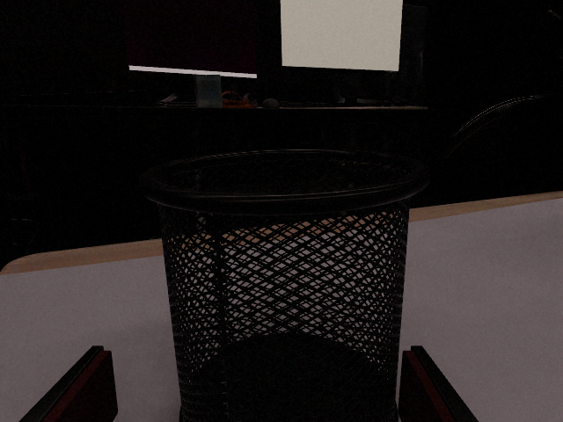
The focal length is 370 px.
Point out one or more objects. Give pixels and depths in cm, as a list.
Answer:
- black mesh cup (228,382): 10.0 cm

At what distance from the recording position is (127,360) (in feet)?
0.579

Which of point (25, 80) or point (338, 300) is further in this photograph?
point (25, 80)

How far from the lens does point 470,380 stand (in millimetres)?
166

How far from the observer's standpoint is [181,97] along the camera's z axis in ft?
6.071

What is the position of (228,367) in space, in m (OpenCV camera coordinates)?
(-0.014, 0.042, 0.099)

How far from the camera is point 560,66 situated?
1.321 metres

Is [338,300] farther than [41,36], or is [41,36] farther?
[41,36]

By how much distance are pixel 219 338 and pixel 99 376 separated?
4.1 cm

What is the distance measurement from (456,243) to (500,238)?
0.154 ft

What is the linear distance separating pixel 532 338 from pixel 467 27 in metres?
1.461

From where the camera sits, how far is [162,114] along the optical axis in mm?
940

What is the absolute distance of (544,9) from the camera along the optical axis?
3.942 feet

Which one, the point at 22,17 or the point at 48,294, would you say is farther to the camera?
the point at 22,17

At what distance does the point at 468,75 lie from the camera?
1.383m

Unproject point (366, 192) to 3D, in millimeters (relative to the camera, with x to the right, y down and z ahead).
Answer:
(19, -4, 82)

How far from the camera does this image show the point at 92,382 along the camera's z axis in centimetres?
10.4

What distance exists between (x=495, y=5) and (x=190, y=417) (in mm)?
1639
